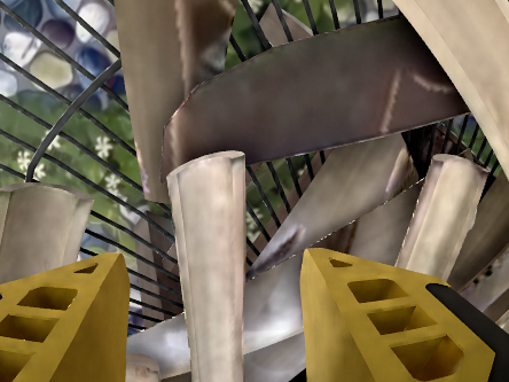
Before approaching the long pale strip at (x=467, y=31), how far must I move horizontally and vertically to be lined up (centimetres)? Move 6.6 centimetres right and 6.0 centimetres up.
Before approaching the spot at pixel (x=396, y=161), how far must I move horizontally and vertically to be lined up (centimetres)? Move 5.9 centimetres right and 1.4 centimetres up.
Before approaching the spot at pixel (x=457, y=145), how far must I move horizontally and vertically to be lined up (centimetres)? Move 9.3 centimetres right and 1.4 centimetres up.
Range to the long pale strip at (x=467, y=31) (centimetres)? 7.9 centimetres.
What depth does the camera see the spot at pixel (x=457, y=145) at (centimetres)? It's 12.1 centimetres away.
Compute the distance along the gripper's forward axis from the finger tips to the spot at pixel (x=396, y=161). Report lengths in centimetres. Approx. 2.8 centimetres.
